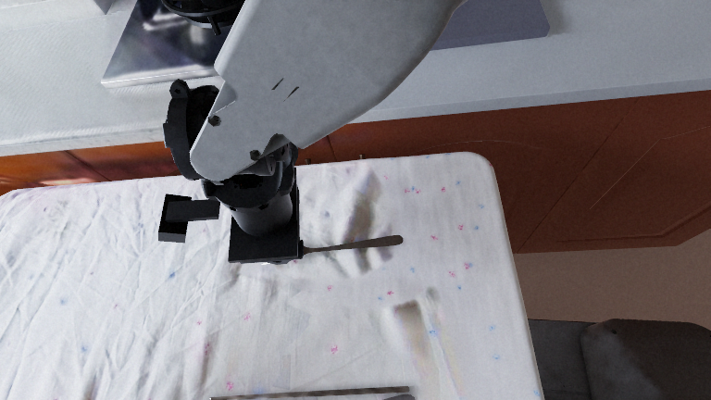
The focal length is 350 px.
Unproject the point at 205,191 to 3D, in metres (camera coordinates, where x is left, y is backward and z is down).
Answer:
(0.123, -0.289, -0.007)

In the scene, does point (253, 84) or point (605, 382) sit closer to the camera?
point (253, 84)

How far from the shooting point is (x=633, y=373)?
0.671m

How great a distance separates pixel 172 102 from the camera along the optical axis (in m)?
0.223

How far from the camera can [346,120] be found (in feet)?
0.692

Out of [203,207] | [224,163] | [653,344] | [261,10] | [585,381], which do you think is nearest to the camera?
[261,10]

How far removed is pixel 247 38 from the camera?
18.2 centimetres

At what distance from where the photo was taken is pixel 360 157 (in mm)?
626

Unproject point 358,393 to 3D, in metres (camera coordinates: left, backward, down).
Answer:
(-0.003, -0.377, 0.208)

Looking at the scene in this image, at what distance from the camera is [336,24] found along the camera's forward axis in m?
0.183

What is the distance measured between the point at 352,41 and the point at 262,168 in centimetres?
10.2

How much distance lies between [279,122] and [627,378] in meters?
0.841

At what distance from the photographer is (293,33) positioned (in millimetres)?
183

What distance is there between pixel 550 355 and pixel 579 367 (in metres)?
0.062

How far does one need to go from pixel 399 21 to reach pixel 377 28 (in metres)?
0.012

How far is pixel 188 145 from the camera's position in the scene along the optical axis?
22.0 centimetres

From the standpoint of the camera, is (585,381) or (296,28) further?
(585,381)
